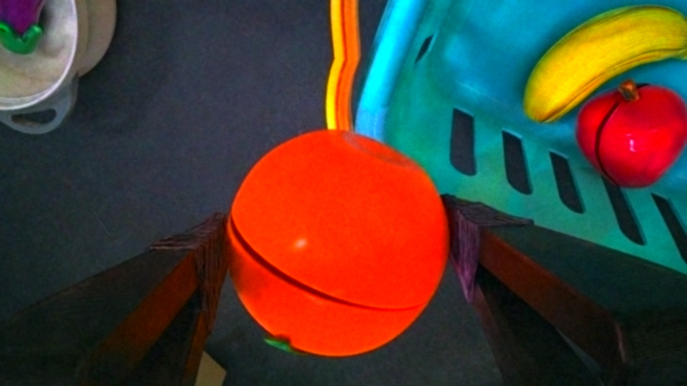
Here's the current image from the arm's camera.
Input: Looking at the gripper, is the red fruit at (651, 149) off to its left or its right?
Output: right
Input: You're trying to reach the yellow banana at (608, 55). Move left or right?
Output: right
Input: Where does the surface at (219, 70) sit, left or right, with respect to the gripper?
Output: left
Input: how much to nudge the hand left or right for the surface at (378, 129)
[inches]
Output: right: 0.8 in
Input: how far do the fingers have to go forward to get to the red fruit at (651, 149)
[inches]
Output: 3.7 in
Input: Quick one: fingertip distance to the surface at (647, 113)? [inches]
Output: 7.5 in
